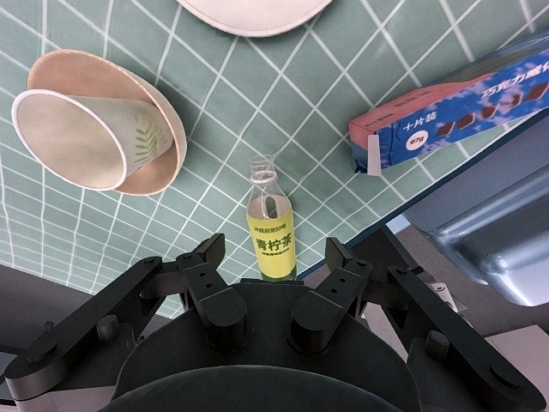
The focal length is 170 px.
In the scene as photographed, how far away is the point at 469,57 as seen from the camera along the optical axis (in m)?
0.155

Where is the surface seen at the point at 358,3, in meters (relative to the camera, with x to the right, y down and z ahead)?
(0.069, -0.166, 0.140)

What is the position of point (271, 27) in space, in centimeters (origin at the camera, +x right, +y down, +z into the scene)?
(-0.2, -14.4, 13.7)

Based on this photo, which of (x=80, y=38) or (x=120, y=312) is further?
(x=80, y=38)

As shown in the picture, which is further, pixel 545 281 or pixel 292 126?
pixel 545 281

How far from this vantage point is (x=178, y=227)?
0.926ft

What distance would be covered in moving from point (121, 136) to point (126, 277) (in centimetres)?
10.5

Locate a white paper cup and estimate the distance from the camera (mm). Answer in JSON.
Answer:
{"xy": [87, 154], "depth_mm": 155}

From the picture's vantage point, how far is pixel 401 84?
6.62 inches

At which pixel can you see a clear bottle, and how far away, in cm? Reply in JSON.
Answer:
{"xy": [276, 261], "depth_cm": 22.9}

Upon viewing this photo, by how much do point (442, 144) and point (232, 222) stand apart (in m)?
0.258

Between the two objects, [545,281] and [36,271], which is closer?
[545,281]

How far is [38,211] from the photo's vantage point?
27.0 cm

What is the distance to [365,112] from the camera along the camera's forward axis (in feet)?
0.597

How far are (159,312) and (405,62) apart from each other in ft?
2.175

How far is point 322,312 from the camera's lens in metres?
0.054

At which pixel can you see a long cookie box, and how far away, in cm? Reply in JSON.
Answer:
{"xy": [392, 137], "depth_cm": 14.2}

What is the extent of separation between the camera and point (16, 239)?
0.309m

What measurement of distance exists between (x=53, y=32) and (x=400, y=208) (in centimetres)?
43.0

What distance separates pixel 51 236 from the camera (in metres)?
0.302
